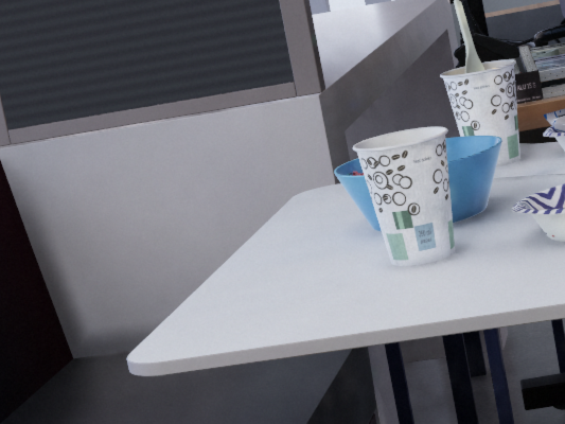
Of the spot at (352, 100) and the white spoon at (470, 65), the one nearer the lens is the white spoon at (470, 65).
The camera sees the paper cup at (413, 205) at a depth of 1.6 metres.
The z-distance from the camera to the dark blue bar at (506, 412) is 2.9 metres.
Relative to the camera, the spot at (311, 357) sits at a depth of 2.4 metres.
